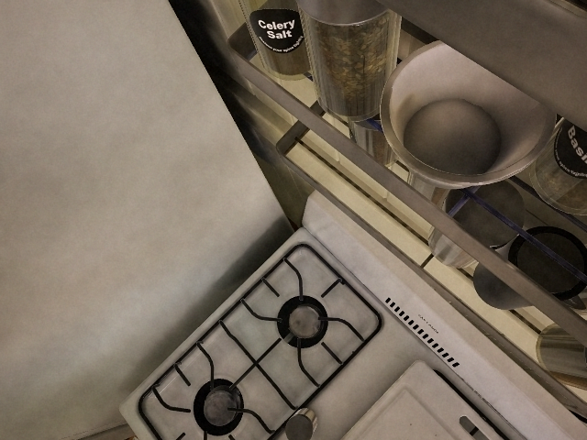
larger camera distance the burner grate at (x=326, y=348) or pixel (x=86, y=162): the burner grate at (x=326, y=348)
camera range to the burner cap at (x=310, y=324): 810 millimeters
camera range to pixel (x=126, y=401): 812 millimeters
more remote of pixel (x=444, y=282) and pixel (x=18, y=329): pixel (x=444, y=282)
